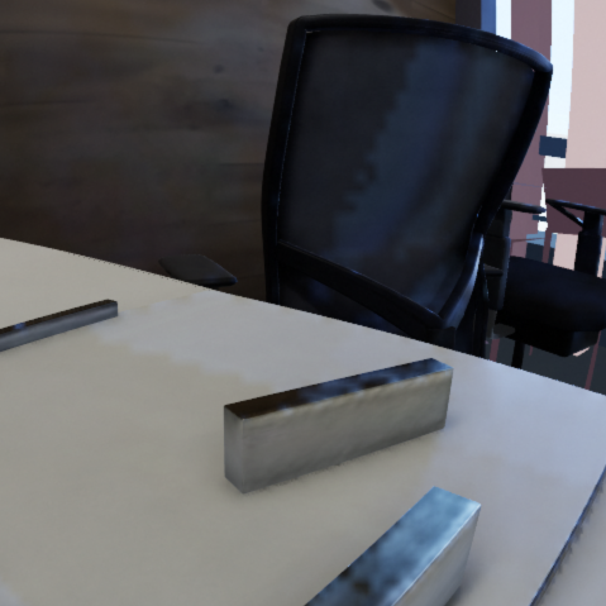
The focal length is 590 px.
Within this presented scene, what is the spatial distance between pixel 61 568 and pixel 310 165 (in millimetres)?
692

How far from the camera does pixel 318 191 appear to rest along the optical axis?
0.764m

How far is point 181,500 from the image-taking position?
4.29 inches

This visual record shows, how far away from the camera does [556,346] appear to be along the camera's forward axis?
1.254 metres

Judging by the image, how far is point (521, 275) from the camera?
1312 mm

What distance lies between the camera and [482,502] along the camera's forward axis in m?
0.112

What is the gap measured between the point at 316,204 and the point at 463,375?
0.611 meters

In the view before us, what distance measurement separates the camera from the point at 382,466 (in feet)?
0.413

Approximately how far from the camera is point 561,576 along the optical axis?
0.098 m

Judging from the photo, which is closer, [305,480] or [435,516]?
[435,516]

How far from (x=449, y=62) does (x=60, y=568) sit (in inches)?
29.57

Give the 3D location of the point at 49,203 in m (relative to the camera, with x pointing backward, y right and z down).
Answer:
(-0.965, -0.435, -0.188)

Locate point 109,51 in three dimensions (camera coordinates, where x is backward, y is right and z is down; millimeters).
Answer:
(-984, -339, -473)

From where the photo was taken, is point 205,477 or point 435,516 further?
point 205,477

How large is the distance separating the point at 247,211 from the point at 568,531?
123.6 centimetres

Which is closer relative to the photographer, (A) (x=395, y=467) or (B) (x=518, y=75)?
(A) (x=395, y=467)

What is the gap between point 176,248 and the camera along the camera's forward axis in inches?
46.59

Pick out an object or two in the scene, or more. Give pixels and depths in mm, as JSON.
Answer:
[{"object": "chair", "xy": [554, 319], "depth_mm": 1105}]
